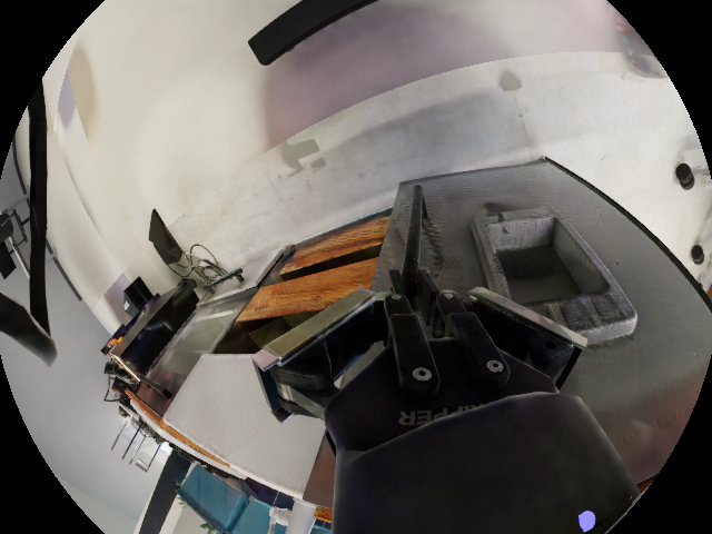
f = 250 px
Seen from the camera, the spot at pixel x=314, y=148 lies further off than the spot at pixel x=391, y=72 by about 13.5 centimetres.
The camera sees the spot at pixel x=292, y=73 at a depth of 43.0 centimetres.
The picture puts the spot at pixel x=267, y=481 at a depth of 14.7 centimetres.
